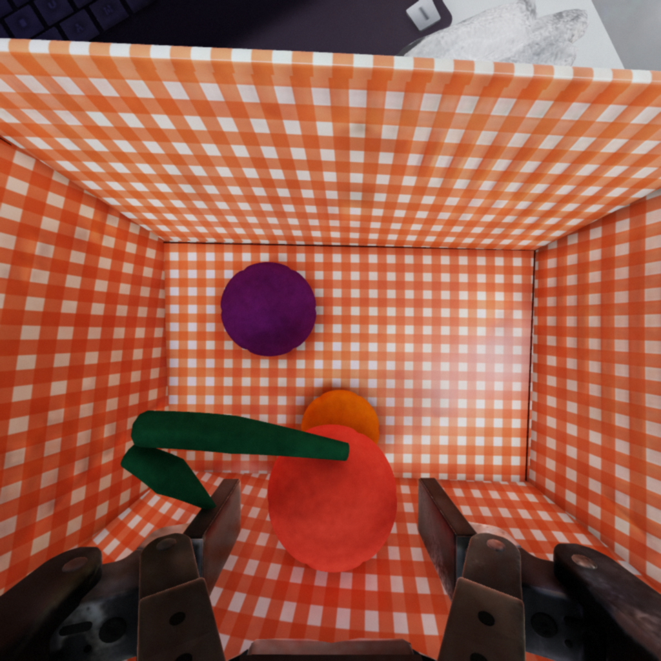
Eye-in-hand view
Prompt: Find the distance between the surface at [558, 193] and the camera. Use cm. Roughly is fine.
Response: 12

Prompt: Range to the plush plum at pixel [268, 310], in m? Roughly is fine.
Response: 0.14

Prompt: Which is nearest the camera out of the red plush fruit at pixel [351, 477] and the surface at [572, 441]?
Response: red plush fruit at pixel [351, 477]

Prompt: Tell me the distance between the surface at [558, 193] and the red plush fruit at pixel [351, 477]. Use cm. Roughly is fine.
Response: 14

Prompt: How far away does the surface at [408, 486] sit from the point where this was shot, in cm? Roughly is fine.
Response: 16

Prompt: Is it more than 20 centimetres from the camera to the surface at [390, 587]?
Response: No

